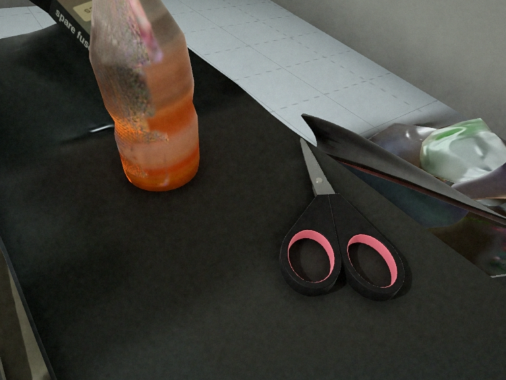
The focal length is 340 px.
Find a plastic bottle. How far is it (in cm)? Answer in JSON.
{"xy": [140, 47], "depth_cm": 14.5}
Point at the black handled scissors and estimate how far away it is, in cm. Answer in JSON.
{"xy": [337, 218], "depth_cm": 18.4}
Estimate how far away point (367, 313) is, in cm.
15.5
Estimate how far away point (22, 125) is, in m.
0.224
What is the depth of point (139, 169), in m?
0.187
